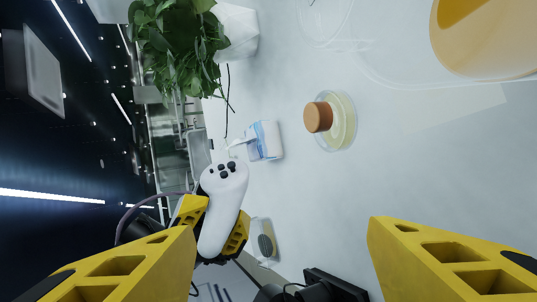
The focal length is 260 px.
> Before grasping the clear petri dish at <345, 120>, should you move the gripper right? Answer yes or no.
Yes
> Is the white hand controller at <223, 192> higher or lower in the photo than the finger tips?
Higher
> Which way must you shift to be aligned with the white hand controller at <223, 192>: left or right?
left
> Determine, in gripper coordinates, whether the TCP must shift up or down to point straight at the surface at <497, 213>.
down
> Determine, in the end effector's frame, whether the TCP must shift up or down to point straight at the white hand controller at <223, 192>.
down
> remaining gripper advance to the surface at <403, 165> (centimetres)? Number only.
20
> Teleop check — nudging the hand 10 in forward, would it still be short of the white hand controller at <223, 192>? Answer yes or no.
No
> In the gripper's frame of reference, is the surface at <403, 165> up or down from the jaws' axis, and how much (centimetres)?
down: 10
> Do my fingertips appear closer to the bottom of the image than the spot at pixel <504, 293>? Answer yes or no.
No
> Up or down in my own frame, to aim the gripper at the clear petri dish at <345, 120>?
down
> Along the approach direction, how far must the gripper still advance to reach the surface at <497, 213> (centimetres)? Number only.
10
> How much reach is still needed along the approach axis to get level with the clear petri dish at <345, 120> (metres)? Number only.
0.28
